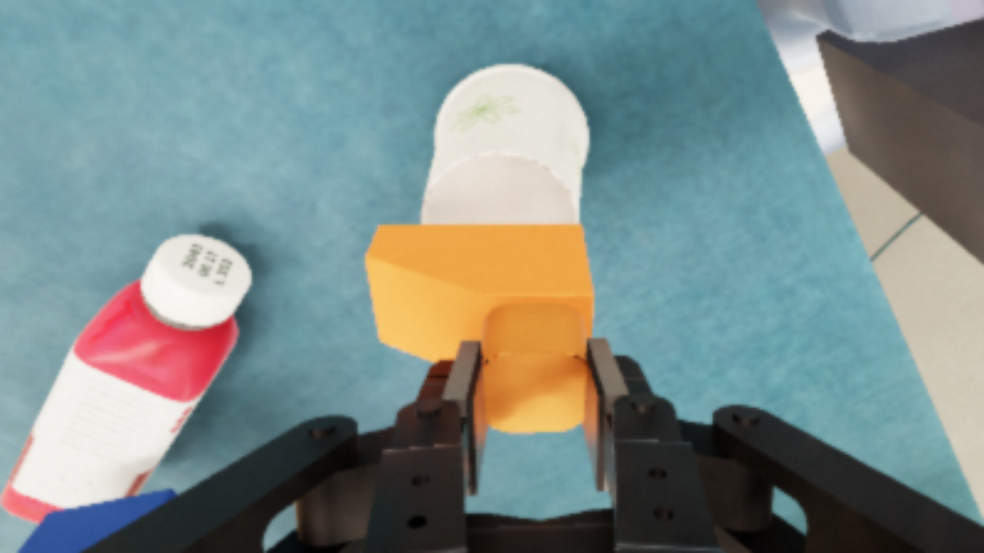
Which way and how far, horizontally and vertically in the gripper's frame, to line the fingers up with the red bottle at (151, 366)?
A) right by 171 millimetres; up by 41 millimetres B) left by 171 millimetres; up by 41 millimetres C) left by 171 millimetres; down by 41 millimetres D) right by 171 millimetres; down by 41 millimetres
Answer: C)
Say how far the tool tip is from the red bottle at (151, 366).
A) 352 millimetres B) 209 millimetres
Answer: B)
